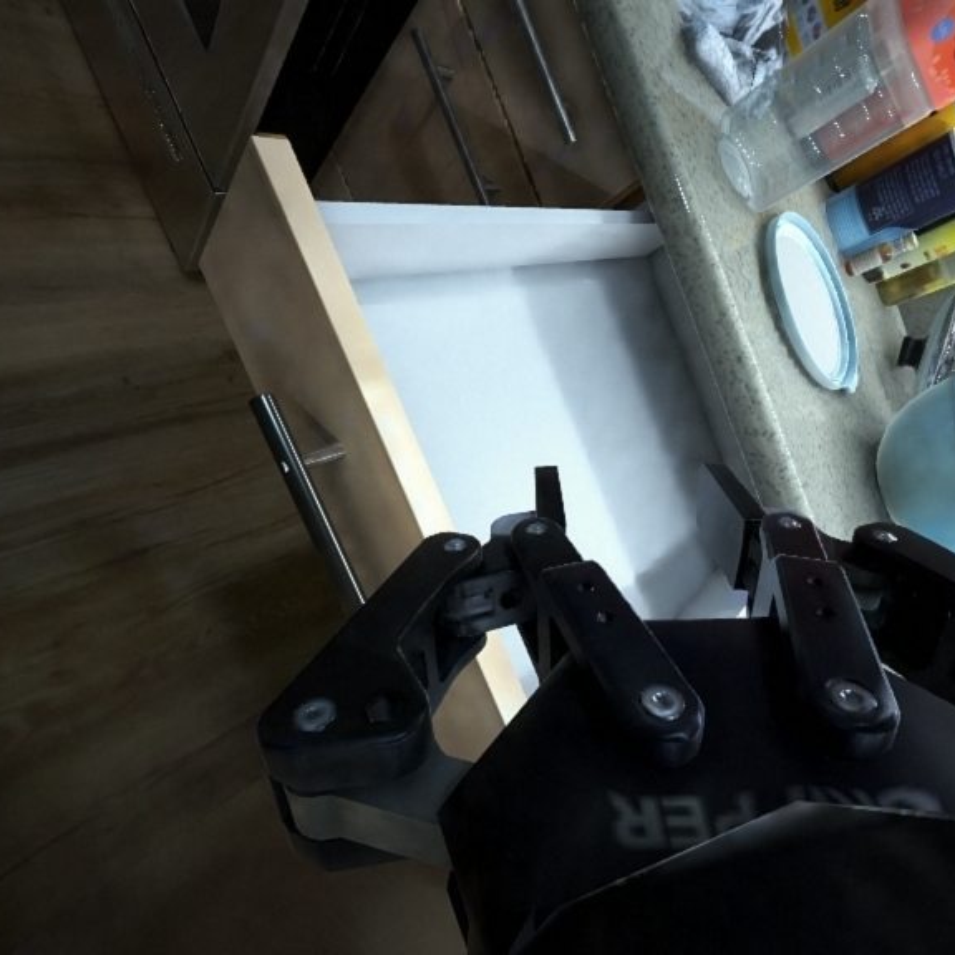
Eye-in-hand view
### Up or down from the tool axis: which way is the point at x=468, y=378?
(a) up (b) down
b

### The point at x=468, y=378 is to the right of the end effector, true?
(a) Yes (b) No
b

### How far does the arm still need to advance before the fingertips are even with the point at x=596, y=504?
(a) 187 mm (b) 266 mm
b

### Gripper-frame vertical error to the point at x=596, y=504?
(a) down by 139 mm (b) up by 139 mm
a

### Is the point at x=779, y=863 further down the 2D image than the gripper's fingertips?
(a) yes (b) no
a

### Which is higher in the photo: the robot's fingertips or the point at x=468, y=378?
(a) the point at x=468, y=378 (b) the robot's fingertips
a

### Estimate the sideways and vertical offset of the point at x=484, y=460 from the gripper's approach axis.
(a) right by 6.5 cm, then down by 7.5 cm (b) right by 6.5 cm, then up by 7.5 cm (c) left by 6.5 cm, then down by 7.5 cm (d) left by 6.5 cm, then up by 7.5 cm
c

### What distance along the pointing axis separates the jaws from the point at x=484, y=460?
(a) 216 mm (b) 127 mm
a

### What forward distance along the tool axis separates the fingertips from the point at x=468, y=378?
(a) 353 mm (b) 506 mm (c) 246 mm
c

